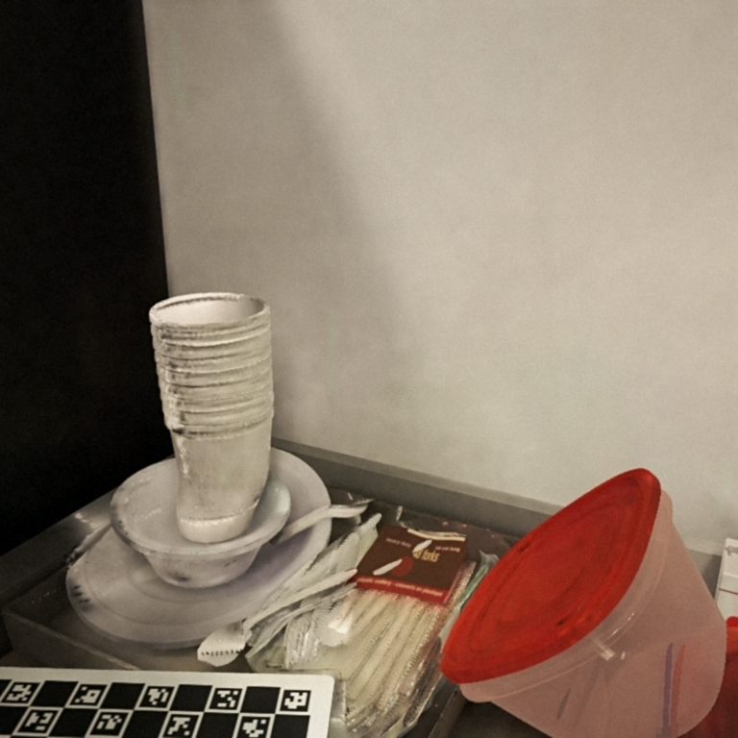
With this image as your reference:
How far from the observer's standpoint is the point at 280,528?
56.5 centimetres

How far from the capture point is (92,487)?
67.1 centimetres

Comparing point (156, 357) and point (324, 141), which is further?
point (324, 141)

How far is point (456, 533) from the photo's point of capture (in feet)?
1.850

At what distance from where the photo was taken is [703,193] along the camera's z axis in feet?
1.623

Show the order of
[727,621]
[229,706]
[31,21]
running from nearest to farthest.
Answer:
[229,706], [727,621], [31,21]

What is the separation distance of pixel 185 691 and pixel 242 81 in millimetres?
471

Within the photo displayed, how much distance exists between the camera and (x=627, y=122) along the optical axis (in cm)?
50.3

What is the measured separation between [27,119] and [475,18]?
335 mm

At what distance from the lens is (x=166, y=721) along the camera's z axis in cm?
40.6

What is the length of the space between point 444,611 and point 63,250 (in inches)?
15.99

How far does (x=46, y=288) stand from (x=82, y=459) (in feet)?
0.509

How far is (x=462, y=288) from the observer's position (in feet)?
1.950

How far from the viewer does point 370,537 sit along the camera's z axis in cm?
57.5

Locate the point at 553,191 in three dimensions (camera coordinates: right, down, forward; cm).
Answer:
(13.3, -12.8, 53.9)

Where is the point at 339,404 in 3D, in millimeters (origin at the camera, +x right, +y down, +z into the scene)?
(-27, 32, 685)

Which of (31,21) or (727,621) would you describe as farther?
(31,21)
